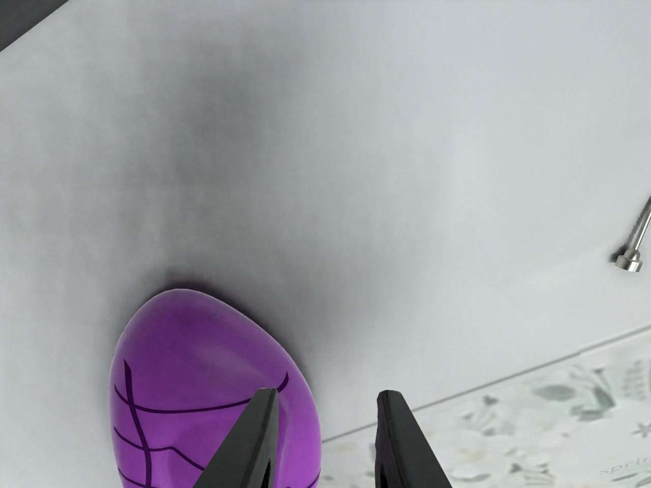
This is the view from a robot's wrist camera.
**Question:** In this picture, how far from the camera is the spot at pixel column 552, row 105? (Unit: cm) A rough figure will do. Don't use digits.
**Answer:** fourteen centimetres

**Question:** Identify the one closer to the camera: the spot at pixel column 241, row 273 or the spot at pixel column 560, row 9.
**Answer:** the spot at pixel column 560, row 9

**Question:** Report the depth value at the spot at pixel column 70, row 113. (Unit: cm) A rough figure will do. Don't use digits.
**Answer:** fifteen centimetres

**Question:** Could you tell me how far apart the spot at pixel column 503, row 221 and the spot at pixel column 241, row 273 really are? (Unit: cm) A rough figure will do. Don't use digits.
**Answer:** eleven centimetres

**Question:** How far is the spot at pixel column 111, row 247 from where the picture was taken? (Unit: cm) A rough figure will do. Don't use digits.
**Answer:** seventeen centimetres

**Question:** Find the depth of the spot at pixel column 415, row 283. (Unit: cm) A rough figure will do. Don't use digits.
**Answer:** eighteen centimetres

